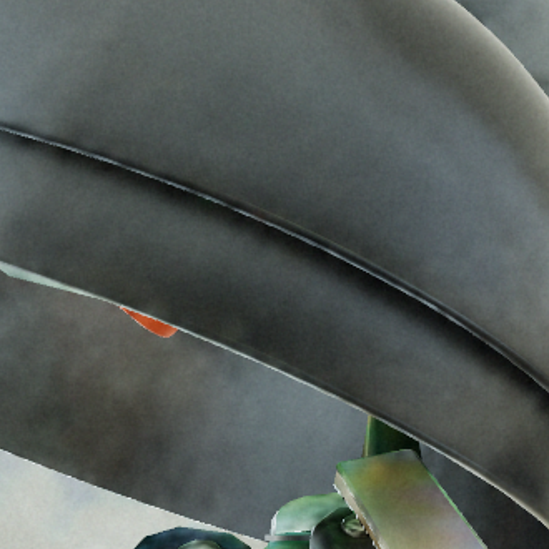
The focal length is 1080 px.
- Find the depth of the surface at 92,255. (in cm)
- About 11.8 cm
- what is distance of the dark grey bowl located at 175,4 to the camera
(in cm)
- About 13.4 cm
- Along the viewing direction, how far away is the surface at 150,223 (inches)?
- About 4.8 in
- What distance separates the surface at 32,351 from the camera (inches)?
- About 10.6 in
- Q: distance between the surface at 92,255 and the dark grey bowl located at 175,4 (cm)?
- About 3.6 cm
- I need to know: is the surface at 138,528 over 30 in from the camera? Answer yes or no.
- No
